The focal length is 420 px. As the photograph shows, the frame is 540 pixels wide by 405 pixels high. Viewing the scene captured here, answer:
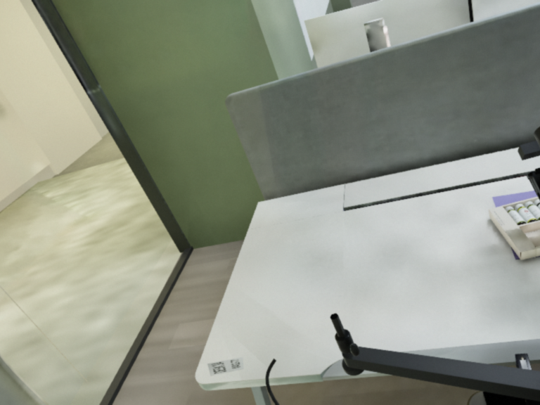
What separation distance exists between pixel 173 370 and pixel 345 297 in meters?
1.32

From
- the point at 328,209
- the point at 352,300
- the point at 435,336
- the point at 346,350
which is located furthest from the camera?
the point at 328,209

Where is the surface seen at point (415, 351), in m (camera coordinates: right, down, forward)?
(0.291, 0.297, 0.831)

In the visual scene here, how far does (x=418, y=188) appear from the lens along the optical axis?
1.30m

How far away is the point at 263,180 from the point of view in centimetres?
157.6

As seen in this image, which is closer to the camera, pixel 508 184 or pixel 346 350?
pixel 346 350

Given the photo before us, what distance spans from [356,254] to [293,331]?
283mm

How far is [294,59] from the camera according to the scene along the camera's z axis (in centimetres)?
258.6

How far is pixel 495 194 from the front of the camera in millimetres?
1148

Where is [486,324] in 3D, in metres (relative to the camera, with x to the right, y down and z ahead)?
(0.432, 0.243, 0.824)

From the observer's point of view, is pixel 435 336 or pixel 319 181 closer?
pixel 435 336

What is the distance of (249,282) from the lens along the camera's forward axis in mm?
1205

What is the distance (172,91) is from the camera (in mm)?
2315

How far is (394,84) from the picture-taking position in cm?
130.0

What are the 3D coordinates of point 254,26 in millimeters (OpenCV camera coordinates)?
(-75, -847, 2050)

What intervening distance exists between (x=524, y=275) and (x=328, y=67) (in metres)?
0.80

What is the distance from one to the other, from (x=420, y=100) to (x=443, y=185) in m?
0.28

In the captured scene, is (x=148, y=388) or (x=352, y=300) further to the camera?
(x=148, y=388)

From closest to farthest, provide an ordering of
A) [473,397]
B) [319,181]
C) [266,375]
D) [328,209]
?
1. [266,375]
2. [473,397]
3. [328,209]
4. [319,181]

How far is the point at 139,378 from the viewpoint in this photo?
207.1 cm

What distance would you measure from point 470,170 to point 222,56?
1.38 meters

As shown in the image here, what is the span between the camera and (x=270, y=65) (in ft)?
7.01

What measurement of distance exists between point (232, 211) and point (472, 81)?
5.627ft
